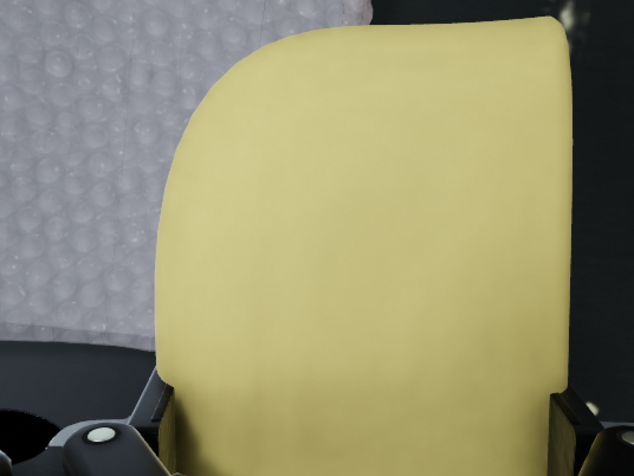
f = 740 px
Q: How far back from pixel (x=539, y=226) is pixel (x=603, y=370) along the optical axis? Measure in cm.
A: 20.3 cm
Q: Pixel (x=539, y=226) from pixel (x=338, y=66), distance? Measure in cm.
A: 4.6 cm
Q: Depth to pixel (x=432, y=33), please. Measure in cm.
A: 13.2 cm
